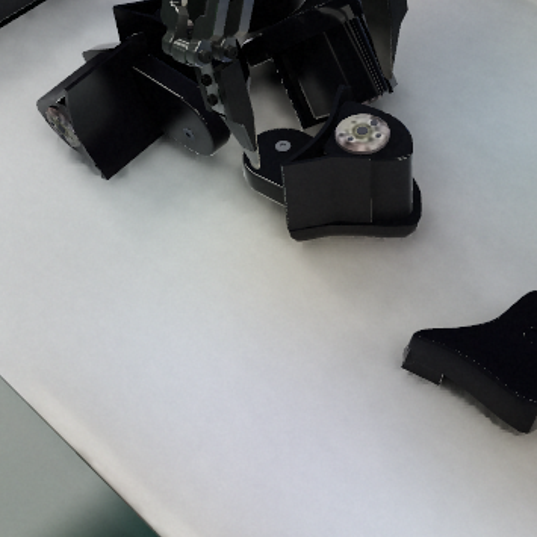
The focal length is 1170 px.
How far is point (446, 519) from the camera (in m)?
0.496
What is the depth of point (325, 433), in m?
0.528
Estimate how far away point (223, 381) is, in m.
0.550
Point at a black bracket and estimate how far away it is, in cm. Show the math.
Position in the image: (153, 100)
Opposite edges: (92, 162), (178, 72)
Span in the image = √((178 − 92)² + (162 − 72)²) = 124 px
Actual span ≈ 6.8 cm
Distance = focal length × actual span ÷ span in the image = 1170 × 6.8 ÷ 124 = 64.2 cm
